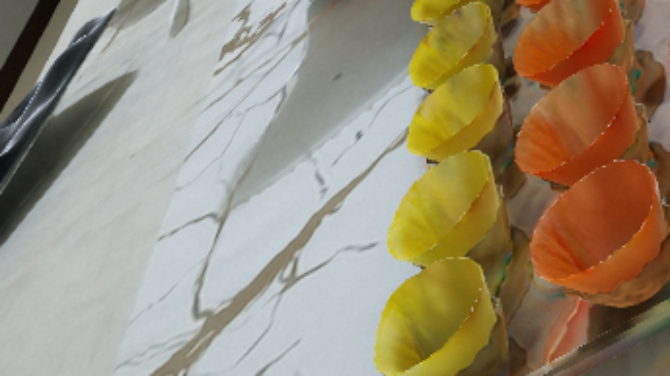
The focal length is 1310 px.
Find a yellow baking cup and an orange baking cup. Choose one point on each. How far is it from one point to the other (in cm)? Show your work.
Yellow baking cup: at (446, 193), depth: about 44.7 cm
Orange baking cup: at (591, 135), depth: about 42.4 cm
Offset across the image: about 4.8 cm
Depth offset = 44.7 - 42.4 = 2.3 cm
Distance = sqrt(offset across the image^2 + depth offset^2) = sqrt(4.8^2 + 2.3^2) = 5.3 cm
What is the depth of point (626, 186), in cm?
37.4
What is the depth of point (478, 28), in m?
0.524
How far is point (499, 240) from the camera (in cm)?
42.4
